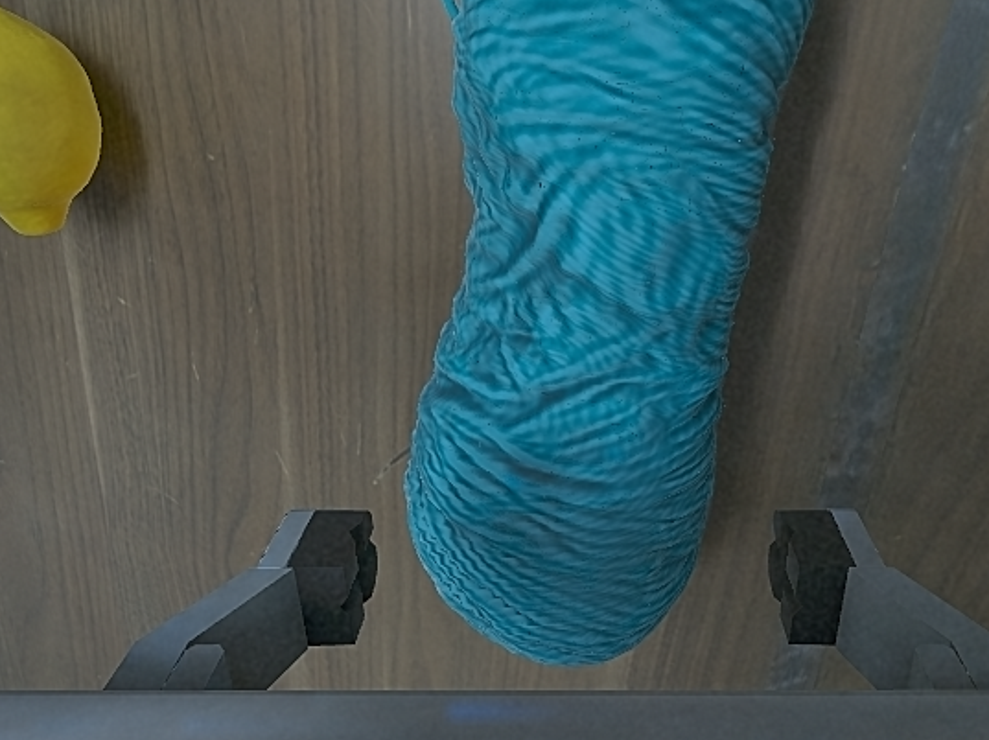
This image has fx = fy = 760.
vertical offset of the teal yarn seen at (639,186) from the tool axis in the gripper's own frame?

up: 5 centimeters

For the spot at (953,98), what's the left/right correction for the gripper?

right: 13 centimeters

How much further along its pointing direction must the tool tip go to reach the level of the teal yarn seen at (639,186)?

6 centimeters

What's the image-vertical offset of the spot at (953,98) from the gripper's line in the wrist camera?

up: 6 centimeters

